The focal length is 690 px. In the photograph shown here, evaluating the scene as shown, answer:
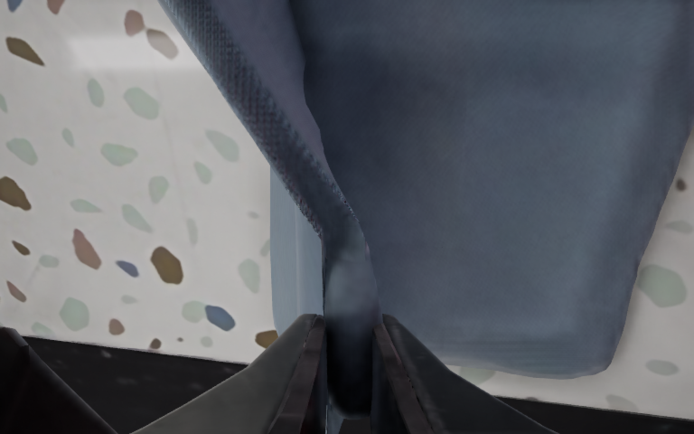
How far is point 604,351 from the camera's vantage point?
0.810 feet

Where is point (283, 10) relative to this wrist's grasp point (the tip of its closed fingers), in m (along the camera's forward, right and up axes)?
(0.076, -0.020, 0.076)

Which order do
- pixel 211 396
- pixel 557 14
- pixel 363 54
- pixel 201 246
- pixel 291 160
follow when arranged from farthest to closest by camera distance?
pixel 201 246 > pixel 363 54 > pixel 557 14 > pixel 291 160 > pixel 211 396

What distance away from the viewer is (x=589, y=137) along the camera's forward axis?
21.2 centimetres

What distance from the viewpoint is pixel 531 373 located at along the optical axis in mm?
260

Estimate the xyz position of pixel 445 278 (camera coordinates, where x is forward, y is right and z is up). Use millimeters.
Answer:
(251, 36, -22)

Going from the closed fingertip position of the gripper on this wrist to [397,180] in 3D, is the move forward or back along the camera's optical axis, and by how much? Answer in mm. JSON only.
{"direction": "forward", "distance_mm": 109}

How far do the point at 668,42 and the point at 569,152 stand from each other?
4.2cm

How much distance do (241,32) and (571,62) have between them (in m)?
0.113

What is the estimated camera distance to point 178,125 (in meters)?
0.264

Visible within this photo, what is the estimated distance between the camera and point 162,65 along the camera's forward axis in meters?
0.254

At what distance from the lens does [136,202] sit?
0.944 ft

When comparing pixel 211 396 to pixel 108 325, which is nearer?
pixel 211 396

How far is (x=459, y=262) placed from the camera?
247mm

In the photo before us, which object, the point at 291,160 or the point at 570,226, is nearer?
the point at 291,160

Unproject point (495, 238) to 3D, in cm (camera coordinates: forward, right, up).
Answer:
(23.9, 5.1, -0.7)

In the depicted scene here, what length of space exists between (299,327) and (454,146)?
126 millimetres

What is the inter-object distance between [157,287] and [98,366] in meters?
0.065

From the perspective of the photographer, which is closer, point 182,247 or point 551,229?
point 551,229

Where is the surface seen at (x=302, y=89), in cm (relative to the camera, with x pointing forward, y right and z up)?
(20.4, -1.3, 3.8)

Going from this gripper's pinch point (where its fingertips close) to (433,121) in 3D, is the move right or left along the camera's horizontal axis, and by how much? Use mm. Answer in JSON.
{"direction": "right", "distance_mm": 27}

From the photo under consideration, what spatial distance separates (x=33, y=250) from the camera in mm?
319

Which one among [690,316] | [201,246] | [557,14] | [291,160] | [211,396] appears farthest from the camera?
[201,246]

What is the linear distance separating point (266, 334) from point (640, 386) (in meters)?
0.152

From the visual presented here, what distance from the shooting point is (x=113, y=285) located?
0.314 m

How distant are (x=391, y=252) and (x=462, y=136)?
0.051m

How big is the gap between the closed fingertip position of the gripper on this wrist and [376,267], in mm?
126
